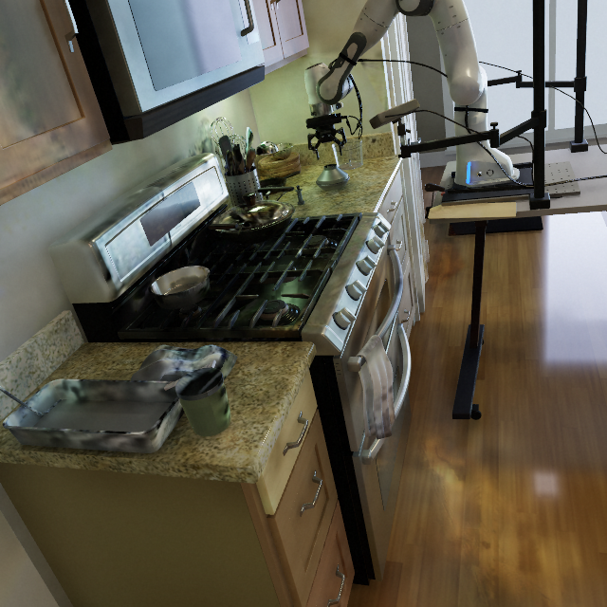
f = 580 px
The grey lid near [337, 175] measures 0.1 m across.
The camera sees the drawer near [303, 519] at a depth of 1.3 m.
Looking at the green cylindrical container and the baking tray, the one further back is the baking tray.
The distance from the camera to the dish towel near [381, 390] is 1.4 m.
